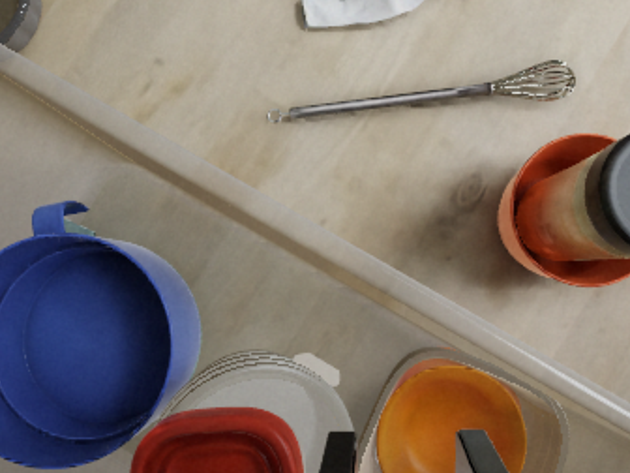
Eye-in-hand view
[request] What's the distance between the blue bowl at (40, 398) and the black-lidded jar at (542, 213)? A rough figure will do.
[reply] 28cm
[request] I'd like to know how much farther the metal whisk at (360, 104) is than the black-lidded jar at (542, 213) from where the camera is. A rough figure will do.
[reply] 5cm
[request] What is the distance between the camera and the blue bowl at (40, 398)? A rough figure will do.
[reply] 28cm
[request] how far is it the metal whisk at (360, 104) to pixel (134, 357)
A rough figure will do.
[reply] 19cm
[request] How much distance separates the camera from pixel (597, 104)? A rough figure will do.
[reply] 27cm
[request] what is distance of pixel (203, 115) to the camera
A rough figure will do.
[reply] 30cm
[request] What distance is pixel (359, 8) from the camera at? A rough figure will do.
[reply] 29cm
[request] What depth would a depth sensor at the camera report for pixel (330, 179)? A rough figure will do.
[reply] 29cm
